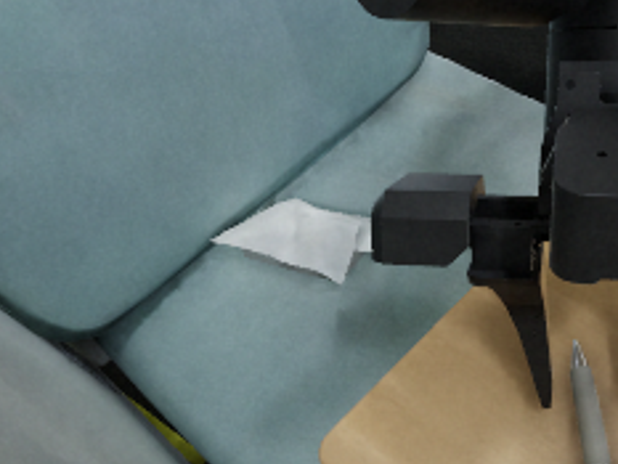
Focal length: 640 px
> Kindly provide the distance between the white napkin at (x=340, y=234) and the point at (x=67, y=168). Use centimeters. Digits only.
27.6
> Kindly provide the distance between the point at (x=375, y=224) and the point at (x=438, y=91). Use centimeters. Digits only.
70.8
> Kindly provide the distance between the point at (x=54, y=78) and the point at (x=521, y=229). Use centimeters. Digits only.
55.5
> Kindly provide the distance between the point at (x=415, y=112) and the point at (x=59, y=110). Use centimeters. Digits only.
42.6
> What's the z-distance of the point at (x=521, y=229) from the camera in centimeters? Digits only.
23.4
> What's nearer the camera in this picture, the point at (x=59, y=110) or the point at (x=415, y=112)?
point at (x=59, y=110)
